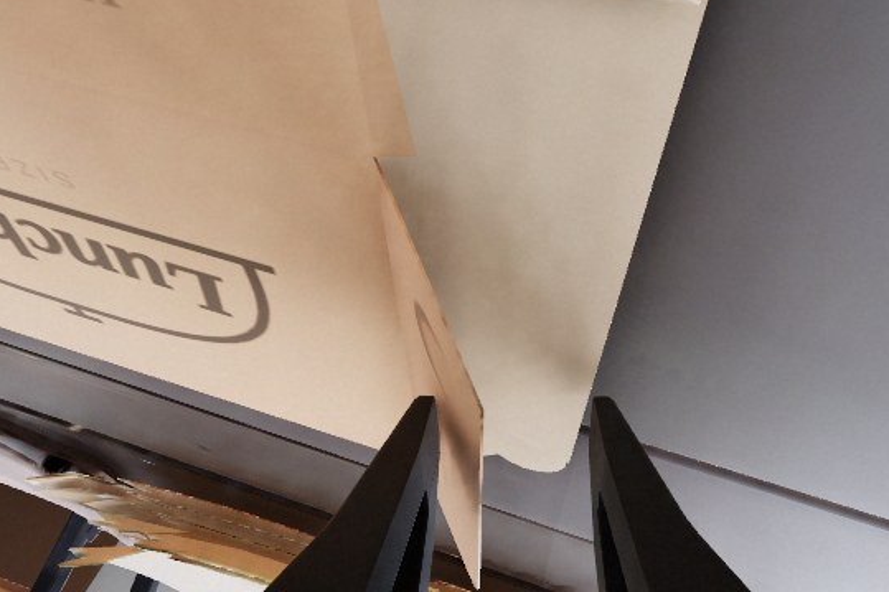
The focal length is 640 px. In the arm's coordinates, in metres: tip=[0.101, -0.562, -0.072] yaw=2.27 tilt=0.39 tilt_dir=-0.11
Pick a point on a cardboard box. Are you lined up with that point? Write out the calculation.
Cardboard box: pixel (264, 566)
Going straight down, the gripper lands at: (530, 366)
Error right in the image ≈ -0.124 m
Error up in the image ≈ -0.224 m
Image right, in the arm's axes = (cos(yaw), sin(yaw)) = (cos(2.27), sin(2.27)) = (-0.644, 0.765)
Image up, in the arm's axes = (-sin(yaw), cos(yaw)) = (-0.765, -0.644)
Move = error right · image right + error up · image up = -0.124 · (-0.644, 0.765) + (-0.224) · (-0.765, -0.644) = (0.251, 0.049) m
Target = tip + move = (0.101, -0.562) + (0.251, 0.049) = (0.352, -0.513) m
Length of the move = √(0.251² + 0.049²) = 0.256 m
Lined up (within 0.02 m)? 0.256 ≥ 0.02, so no
